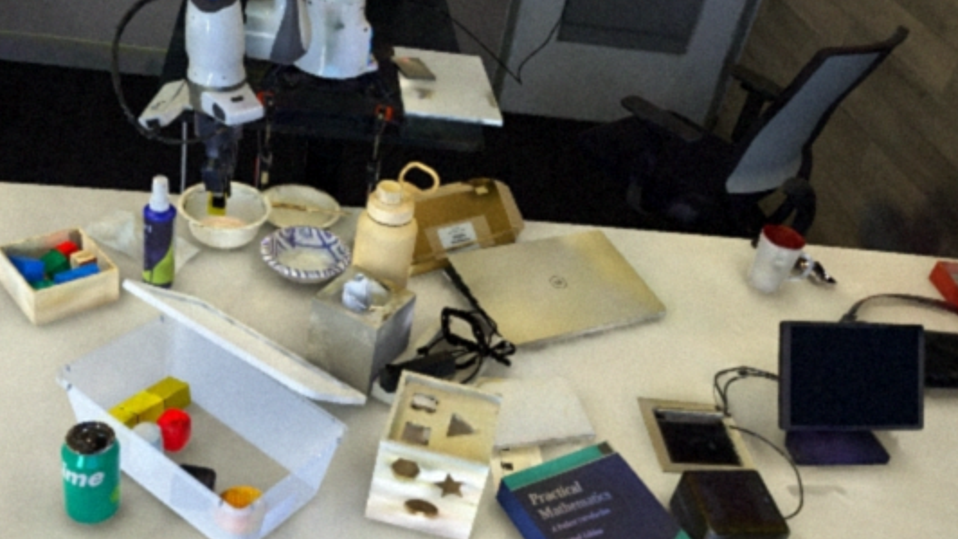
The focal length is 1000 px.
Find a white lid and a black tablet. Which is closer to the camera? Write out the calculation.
White lid: at (308, 379), depth ≈ 138.1 cm
Black tablet: at (832, 363), depth ≈ 153.1 cm
Comparison: 138.1 < 153.1
Answer: white lid
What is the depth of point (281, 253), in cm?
171.5
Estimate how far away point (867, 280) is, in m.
2.046
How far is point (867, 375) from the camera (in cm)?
154.6
